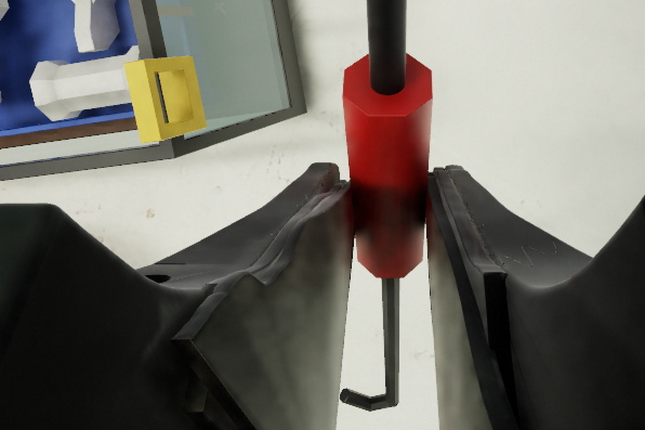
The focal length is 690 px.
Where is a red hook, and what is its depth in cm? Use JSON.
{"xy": [387, 204], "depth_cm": 13.2}
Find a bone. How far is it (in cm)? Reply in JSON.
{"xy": [74, 82], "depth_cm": 30.5}
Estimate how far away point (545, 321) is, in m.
0.054
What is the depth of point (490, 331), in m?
0.072
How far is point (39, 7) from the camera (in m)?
0.328
